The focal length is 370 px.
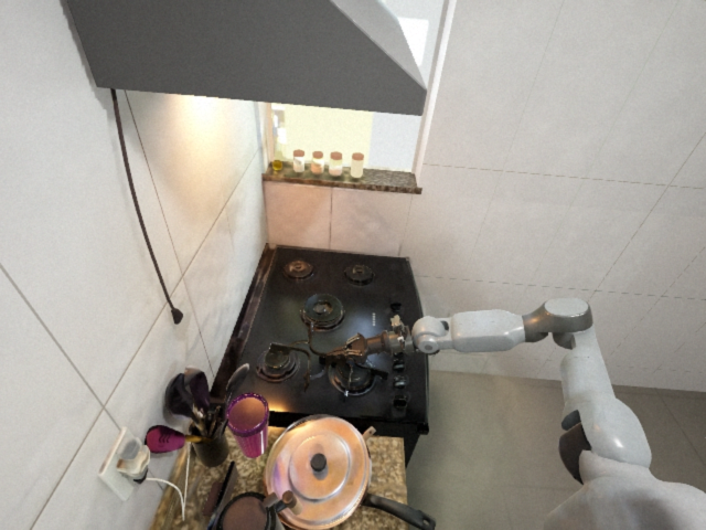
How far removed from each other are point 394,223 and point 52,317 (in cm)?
127.9

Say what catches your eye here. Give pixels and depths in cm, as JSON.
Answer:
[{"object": "black thermos jug", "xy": [289, 499], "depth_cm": 69.6}, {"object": "black ladle", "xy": [174, 392], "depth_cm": 84.8}, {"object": "frying pan", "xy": [409, 511], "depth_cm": 83.1}, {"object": "utensil holder", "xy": [206, 452], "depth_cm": 88.4}, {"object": "black stove grate", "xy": [339, 363], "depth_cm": 110.8}]

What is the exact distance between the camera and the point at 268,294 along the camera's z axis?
1.456 m

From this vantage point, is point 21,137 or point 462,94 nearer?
point 21,137

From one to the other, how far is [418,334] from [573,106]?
0.962 meters

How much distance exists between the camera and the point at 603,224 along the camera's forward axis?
1.559m

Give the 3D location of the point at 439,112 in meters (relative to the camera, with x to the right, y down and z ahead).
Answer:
(0.304, -0.536, 1.292)

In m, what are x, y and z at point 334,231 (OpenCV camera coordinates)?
(-0.081, -0.150, 1.639)

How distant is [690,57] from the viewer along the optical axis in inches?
45.47

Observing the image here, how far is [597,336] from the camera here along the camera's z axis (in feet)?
6.616

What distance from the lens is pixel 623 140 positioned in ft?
4.360

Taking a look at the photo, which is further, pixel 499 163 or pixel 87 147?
pixel 499 163

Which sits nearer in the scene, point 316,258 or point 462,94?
point 462,94

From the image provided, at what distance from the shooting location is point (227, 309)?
120.1 cm

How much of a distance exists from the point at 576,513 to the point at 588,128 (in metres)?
1.242

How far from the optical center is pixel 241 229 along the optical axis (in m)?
1.272

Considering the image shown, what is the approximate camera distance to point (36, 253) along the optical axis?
0.454 meters

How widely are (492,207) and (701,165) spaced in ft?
2.456
